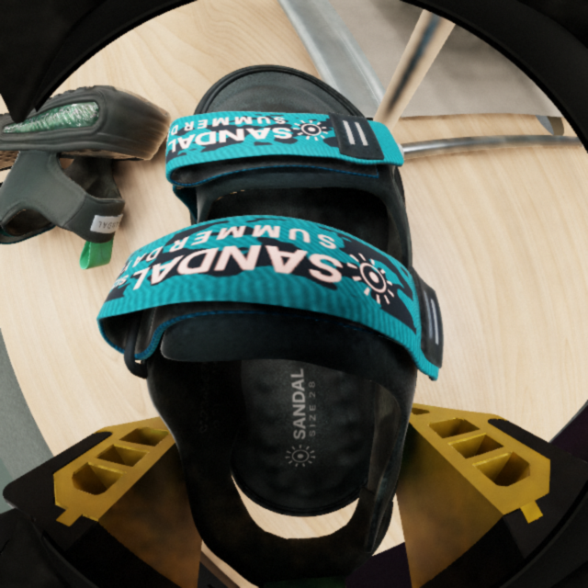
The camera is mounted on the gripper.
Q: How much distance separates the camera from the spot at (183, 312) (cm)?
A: 4.3 cm, roughly.
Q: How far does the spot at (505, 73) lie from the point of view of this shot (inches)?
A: Approximately 5.9 in.
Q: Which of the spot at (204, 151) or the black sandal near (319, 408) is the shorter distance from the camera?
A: The spot at (204, 151) is in front.
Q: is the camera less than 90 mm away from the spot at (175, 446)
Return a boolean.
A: true
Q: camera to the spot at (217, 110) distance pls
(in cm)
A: About 9.4 cm.
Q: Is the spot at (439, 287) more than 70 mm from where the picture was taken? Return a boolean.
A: true
